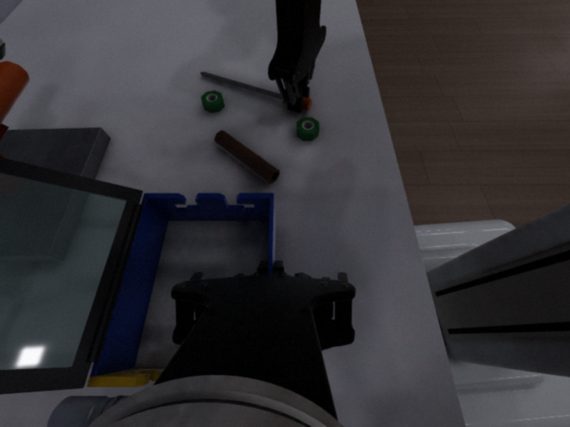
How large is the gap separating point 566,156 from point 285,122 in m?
1.641

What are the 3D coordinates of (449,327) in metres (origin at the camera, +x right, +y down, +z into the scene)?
(0.346, 0.240, 0.522)

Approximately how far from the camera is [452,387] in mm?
183

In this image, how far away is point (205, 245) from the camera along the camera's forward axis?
0.213 m

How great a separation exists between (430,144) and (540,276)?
3.560ft

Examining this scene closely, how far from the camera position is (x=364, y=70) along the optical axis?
0.349m

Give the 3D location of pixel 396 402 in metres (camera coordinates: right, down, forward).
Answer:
(0.081, 0.137, 0.179)

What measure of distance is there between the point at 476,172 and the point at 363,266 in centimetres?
127.8

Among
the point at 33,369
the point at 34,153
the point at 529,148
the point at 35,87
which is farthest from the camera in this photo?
the point at 529,148

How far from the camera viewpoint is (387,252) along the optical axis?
23.0 centimetres

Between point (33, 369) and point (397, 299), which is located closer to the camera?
point (33, 369)

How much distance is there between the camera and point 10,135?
276 millimetres

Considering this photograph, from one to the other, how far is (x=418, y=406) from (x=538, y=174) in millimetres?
1497

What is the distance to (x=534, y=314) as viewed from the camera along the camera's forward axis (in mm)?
341

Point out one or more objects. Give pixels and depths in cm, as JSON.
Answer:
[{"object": "collar", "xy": [307, 132], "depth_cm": 28.1}, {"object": "brown cylinder", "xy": [269, 171], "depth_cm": 25.1}]

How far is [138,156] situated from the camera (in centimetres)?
28.4

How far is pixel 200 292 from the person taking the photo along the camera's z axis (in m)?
0.113

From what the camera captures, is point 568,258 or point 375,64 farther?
point 375,64
